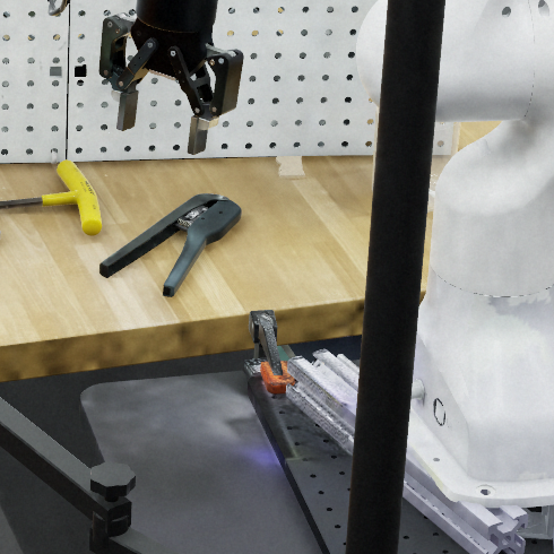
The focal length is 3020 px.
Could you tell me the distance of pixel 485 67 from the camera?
2338 mm

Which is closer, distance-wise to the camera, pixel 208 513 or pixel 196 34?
pixel 208 513

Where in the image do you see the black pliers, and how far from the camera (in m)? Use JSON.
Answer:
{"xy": [217, 219], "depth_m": 2.980}

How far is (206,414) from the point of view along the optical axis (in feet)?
8.650

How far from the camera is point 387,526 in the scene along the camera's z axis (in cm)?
187.5

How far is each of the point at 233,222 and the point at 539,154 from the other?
0.646 metres

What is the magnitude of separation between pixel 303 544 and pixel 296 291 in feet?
1.559

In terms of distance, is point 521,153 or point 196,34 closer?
point 521,153

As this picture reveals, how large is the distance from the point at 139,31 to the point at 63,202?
0.888 ft

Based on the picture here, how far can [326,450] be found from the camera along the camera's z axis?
2563 mm

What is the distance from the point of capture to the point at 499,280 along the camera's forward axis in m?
2.438

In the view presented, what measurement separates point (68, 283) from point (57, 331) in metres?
0.092

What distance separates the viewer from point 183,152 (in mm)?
3113

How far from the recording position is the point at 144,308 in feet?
9.352

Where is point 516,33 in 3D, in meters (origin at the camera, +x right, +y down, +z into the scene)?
(0.185, -0.188, 2.339)

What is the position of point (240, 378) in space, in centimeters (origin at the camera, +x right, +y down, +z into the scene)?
(-3.3, 9.0, 269.3)

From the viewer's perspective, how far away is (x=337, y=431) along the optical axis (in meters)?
2.565
